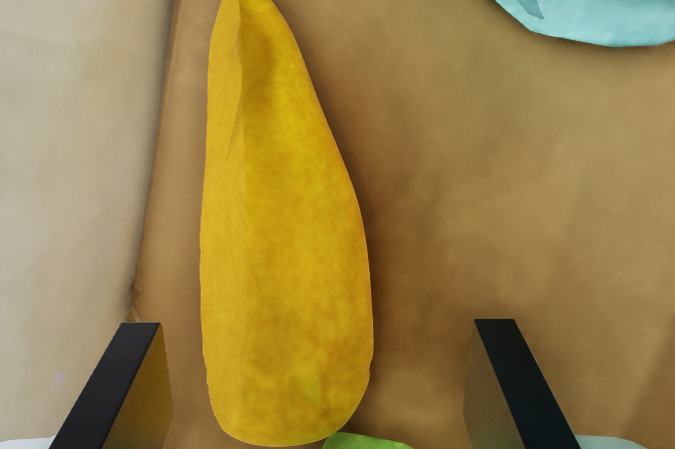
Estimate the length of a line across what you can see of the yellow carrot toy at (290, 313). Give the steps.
True size ≈ 3.9 cm
Edges: (202, 339), (370, 290)
Apparent size = √((370 - 202)² + (339 - 290)²) = 175 px
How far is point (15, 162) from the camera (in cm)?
12.2
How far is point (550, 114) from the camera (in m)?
0.12
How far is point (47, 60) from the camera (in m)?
0.12
